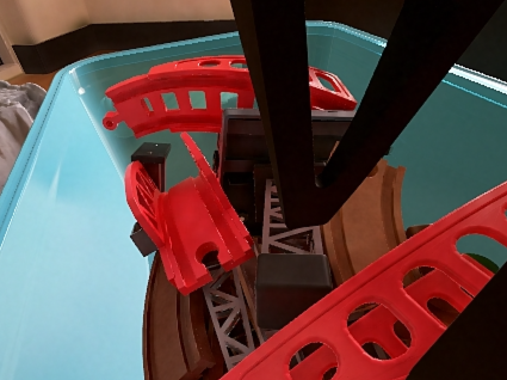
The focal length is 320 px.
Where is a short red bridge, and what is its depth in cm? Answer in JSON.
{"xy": [184, 210], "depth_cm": 19.0}
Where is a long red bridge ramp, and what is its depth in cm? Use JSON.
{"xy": [130, 89], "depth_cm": 23.4}
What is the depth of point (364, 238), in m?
0.156
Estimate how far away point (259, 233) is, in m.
0.247
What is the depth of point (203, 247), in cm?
16.5
